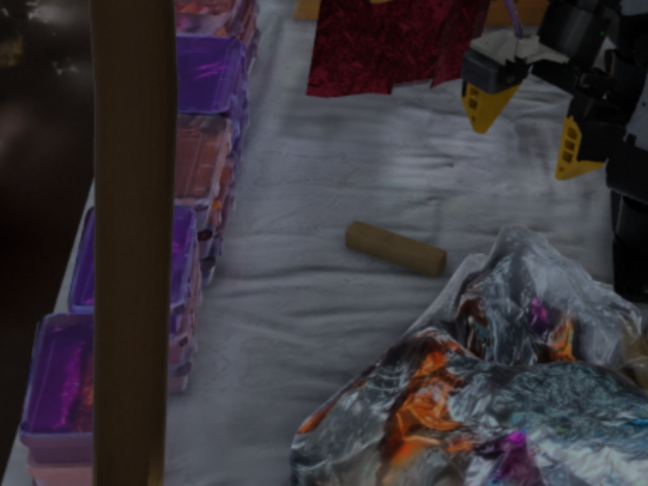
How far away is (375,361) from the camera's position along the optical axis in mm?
1493

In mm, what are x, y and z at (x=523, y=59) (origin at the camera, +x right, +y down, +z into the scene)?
(166, -152, 1234)

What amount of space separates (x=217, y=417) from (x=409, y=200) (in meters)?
0.413

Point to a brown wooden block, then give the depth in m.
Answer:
[431,257], 1.654 m

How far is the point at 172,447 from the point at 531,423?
0.373 m

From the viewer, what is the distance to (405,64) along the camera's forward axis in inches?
71.78

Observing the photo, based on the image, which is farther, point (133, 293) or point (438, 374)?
point (438, 374)

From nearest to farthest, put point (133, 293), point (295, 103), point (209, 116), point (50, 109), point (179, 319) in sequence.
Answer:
point (133, 293) → point (179, 319) → point (209, 116) → point (295, 103) → point (50, 109)

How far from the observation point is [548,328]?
1516 mm

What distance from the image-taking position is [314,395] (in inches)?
59.96

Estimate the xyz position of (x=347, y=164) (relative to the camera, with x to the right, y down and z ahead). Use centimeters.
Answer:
(2.9, -9.7, 183.1)

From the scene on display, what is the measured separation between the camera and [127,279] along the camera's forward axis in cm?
101.2

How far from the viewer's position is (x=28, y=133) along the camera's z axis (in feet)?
10.170

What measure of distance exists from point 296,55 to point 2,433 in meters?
0.860

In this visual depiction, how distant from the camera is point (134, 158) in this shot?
96.5cm

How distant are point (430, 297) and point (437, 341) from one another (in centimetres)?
23.6

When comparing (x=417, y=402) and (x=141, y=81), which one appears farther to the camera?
(x=417, y=402)

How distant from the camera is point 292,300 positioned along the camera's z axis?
1636mm
